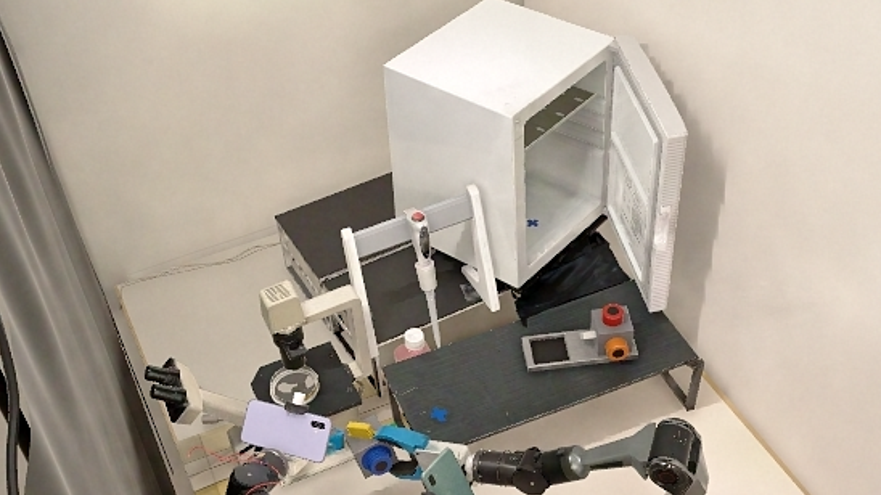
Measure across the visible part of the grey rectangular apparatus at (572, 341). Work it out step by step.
Real span ≈ 22.0 cm
Endpoints: (524, 351), (633, 329)
Span in the image = sqrt((633 - 524)^2 + (351 - 329)^2) = 111 px
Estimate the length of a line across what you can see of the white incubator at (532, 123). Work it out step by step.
Real span ≈ 56.7 cm
Endpoints: (511, 290), (547, 14)
Span in the image = sqrt((547 - 511)^2 + (290 - 14)^2) = 278 px
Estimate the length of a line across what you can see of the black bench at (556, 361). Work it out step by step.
Real span ≈ 61.1 cm
Endpoints: (387, 387), (689, 341)
Span in the image = sqrt((689 - 387)^2 + (387 - 341)^2) = 305 px
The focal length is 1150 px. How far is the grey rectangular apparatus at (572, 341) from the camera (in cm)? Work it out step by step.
Distance from the camera = focal length * real span / span in the image = 1150 * 22.0 / 111 = 227.9 cm
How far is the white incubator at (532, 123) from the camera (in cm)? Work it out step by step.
Distance from the camera = focal length * real span / span in the image = 1150 * 56.7 / 278 = 234.6 cm
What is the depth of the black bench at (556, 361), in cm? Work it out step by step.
Distance from the camera = focal length * real span / span in the image = 1150 * 61.1 / 305 = 230.4 cm
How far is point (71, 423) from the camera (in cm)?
168.5
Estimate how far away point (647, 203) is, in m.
2.192
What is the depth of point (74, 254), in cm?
246.0
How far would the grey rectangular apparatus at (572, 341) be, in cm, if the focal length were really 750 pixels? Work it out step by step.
Distance from the camera = focal length * real span / span in the image = 750 * 22.0 / 111 = 148.6 cm
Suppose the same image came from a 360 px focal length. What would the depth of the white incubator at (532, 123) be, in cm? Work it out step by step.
Distance from the camera = focal length * real span / span in the image = 360 * 56.7 / 278 = 73.4 cm
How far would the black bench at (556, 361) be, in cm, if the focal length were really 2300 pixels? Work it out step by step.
Distance from the camera = focal length * real span / span in the image = 2300 * 61.1 / 305 = 460.8 cm
